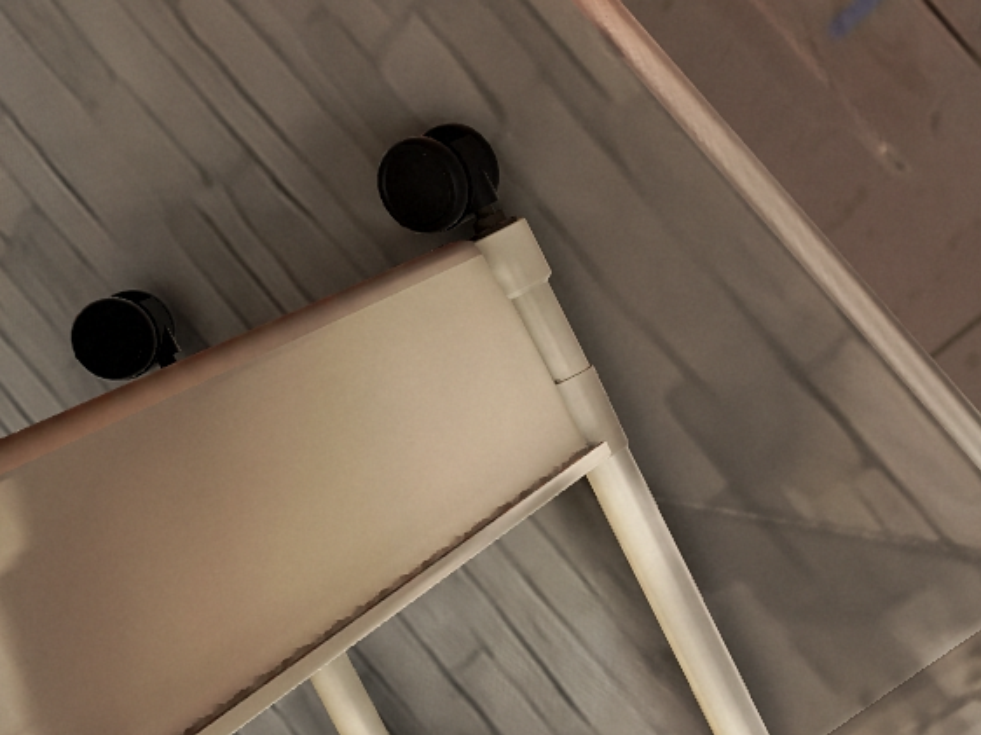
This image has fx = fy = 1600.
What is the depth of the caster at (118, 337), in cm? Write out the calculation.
Actual span ≈ 3.7 cm
Endpoints: (75, 354), (174, 317)
Span in the image = √((174 − 75)² + (354 − 317)²) = 106 px
Depth = focal length × actual span ÷ span in the image = 1600 × 3.7 ÷ 106 = 55.8 cm
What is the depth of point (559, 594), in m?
0.542
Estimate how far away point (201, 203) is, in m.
0.555
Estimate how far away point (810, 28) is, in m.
0.937
